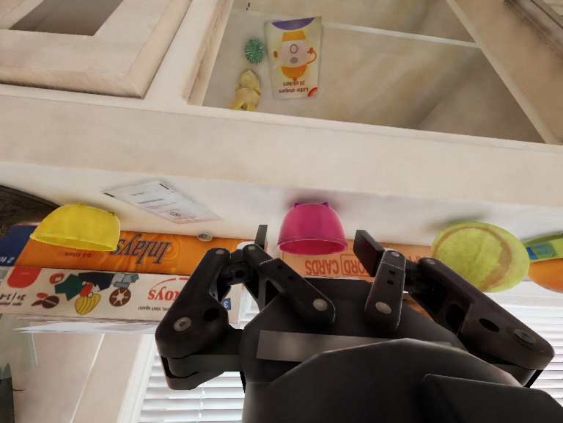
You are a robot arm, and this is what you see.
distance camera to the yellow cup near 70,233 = 0.160m.
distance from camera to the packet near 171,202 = 0.159m.
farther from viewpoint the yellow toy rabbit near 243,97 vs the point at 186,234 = The yellow toy rabbit near 243,97.
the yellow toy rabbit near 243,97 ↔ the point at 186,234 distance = 0.307m.
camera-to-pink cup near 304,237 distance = 0.135m.
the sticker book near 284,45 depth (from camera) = 0.378m.
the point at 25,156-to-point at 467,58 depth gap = 0.260m.
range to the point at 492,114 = 0.358m.
